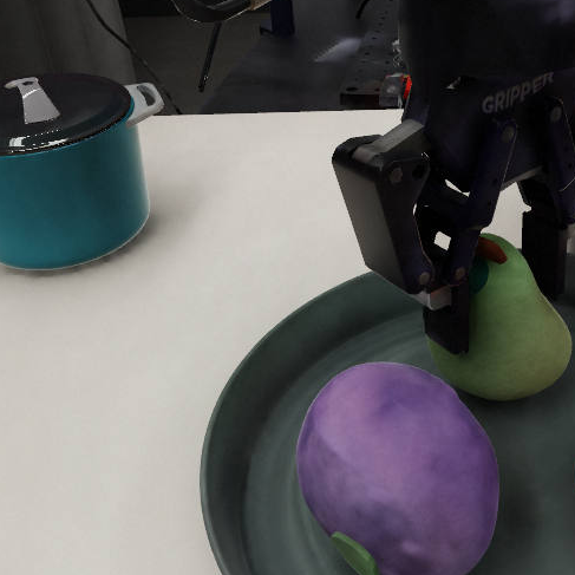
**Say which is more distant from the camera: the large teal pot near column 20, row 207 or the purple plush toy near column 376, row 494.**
large teal pot

